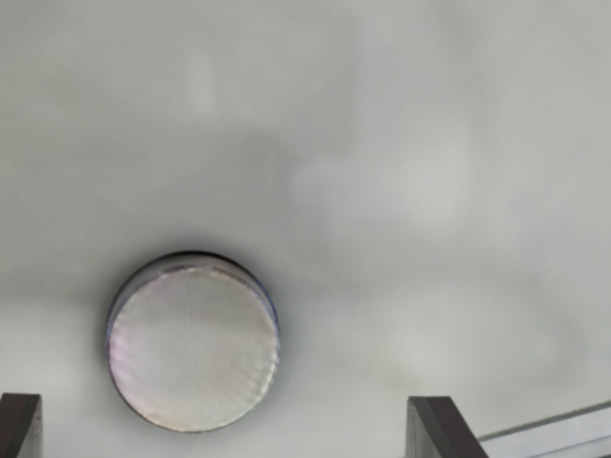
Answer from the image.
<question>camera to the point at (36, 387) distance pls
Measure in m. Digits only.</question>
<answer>0.275</answer>
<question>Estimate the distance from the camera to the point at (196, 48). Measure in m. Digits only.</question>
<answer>0.262</answer>
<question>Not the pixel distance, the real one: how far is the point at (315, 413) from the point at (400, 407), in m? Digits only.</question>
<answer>0.022</answer>
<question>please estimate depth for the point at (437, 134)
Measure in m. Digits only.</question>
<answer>0.273</answer>
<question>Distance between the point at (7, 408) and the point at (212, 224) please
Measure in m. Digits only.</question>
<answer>0.096</answer>
